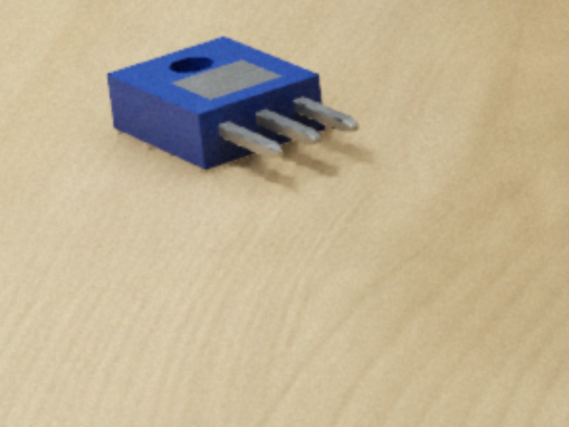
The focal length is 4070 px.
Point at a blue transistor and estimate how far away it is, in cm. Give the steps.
Position in the image: (154, 99)
Edges: (129, 134), (318, 75)
Size in pixels = √((318 − 129)² + (134 − 75)²) = 198 px
True size ≈ 3.8 cm
Distance from the camera = focal length × true size ÷ size in pixels = 4070 × 3.8 ÷ 198 = 78.1 cm
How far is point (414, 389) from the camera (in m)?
0.62
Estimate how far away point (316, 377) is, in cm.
63.4
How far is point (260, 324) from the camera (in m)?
0.66
